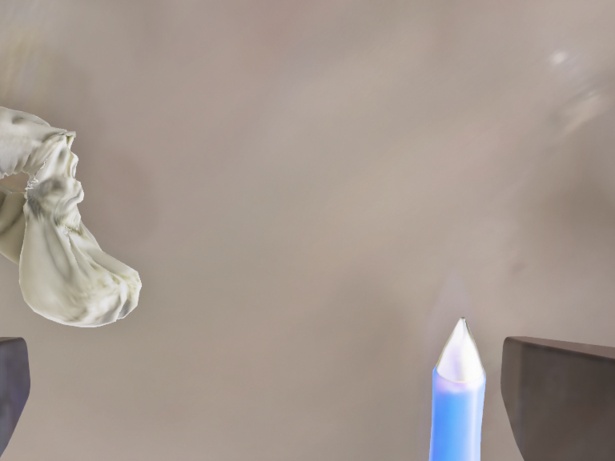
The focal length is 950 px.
Query: What's the spatial distance between pixel (447, 359) and the blue pen located at (464, 419)? (Unit: centimetres) Format: JSON
Result: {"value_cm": 1.9}
Query: Nearer to camera: the blue pen located at (464, 419), or pixel (36, 220)? Format: JSON
Result: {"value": "pixel (36, 220)"}
Query: the depth at pixel (447, 359)? (Unit: centimetres) Format: JSON
Result: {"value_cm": 23.5}
Query: What distance is pixel (516, 425) from the camera at? (Unit: centimetres) Format: JSON
Result: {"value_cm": 15.3}
